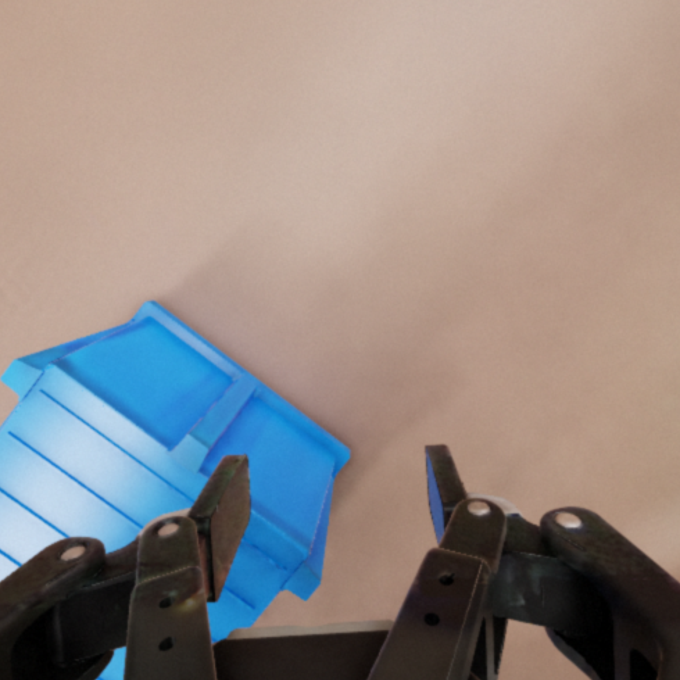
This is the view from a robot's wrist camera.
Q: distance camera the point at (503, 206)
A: Close to 16.4in.
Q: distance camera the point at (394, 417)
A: Close to 18.3in.
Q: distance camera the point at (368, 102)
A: Close to 15.9in.
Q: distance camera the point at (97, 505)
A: Close to 12.9in.
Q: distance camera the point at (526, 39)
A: Close to 15.2in.
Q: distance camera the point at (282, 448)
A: Close to 16.1in.
